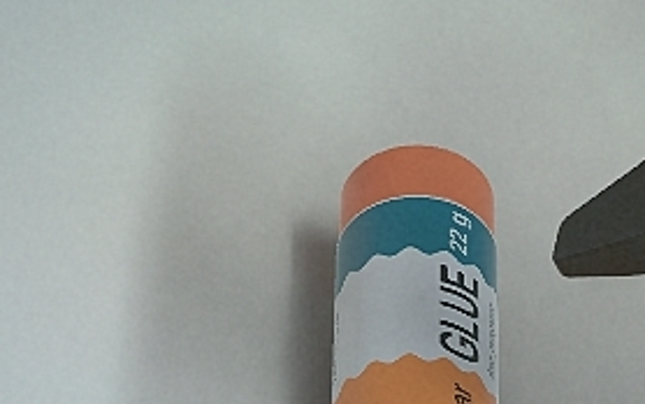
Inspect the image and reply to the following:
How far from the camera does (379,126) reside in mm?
950

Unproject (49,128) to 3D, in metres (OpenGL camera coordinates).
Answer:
(-0.048, 0.013, -0.907)

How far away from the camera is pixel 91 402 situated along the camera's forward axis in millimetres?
861

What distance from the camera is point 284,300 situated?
2.962 feet

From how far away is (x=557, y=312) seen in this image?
0.935 m

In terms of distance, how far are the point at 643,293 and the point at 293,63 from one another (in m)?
0.077

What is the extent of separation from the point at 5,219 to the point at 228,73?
0.239 feet

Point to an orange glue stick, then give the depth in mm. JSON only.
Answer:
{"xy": [435, 237], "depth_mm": 888}

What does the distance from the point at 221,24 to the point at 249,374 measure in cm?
9.1

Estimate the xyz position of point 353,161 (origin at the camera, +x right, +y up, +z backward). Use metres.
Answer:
(0.006, 0.007, -0.940)

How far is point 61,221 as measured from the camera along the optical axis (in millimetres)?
891

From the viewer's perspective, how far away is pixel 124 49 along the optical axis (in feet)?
3.060

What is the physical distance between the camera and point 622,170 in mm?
974

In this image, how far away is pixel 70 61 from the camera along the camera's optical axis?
923 millimetres
